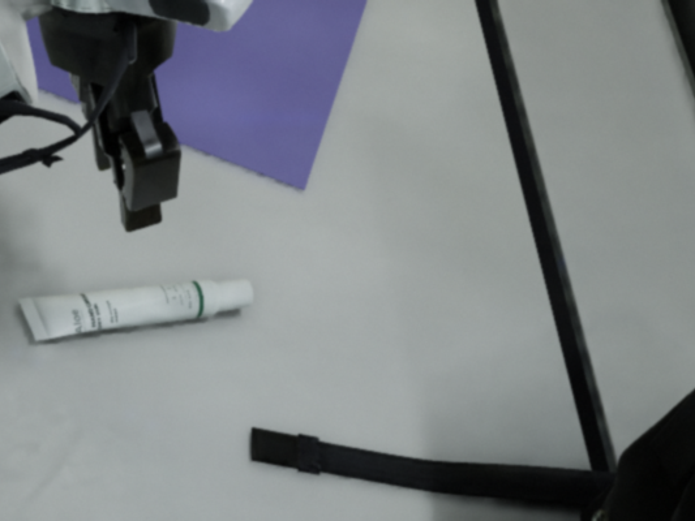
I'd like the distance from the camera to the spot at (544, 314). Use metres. Around 1.5 metres
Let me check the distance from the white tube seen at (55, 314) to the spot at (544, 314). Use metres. Around 0.3 metres
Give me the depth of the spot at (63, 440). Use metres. Around 1.3 metres
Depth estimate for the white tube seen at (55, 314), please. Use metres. Around 1.3 metres
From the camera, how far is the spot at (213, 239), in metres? Around 1.4 metres
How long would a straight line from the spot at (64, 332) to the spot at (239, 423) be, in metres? Around 0.1 metres
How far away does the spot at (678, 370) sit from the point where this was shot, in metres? Around 1.5 metres
